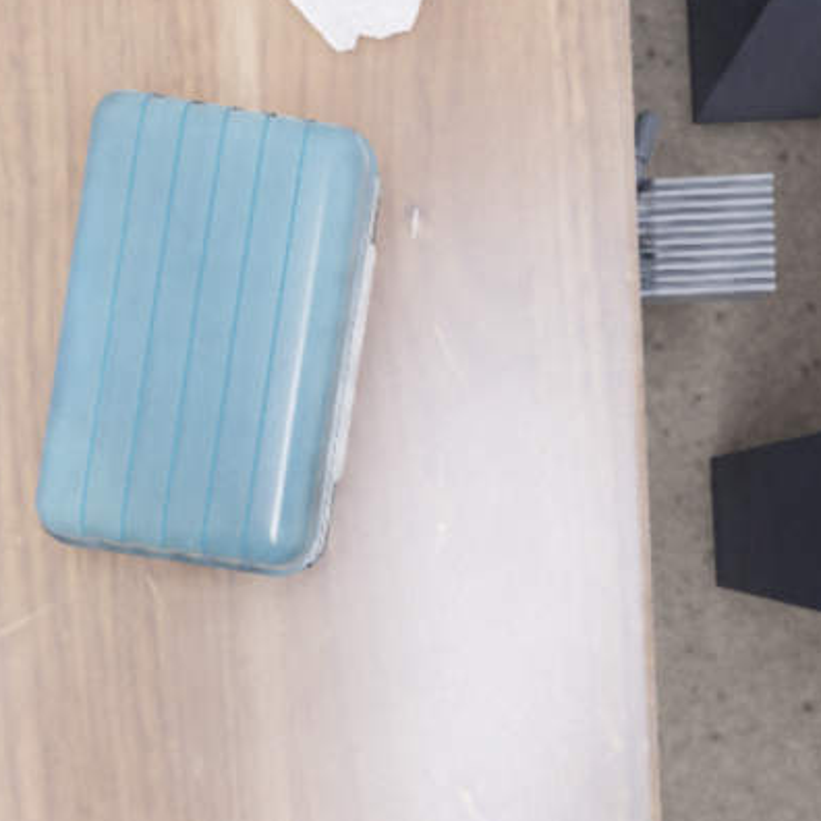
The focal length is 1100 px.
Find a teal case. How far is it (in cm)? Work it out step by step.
Position in the image: (139, 419)
Edges: (178, 561), (247, 110)
Apparent span = sqrt((247 - 178)**2 + (561 - 110)**2) = 456 px
Real span ~ 11.3 cm
Distance = focal length * real span / apparent span = 1100 * 11.3 / 456 = 27.3 cm
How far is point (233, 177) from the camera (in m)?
0.272
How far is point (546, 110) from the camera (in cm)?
32.2
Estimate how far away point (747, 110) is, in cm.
115.9
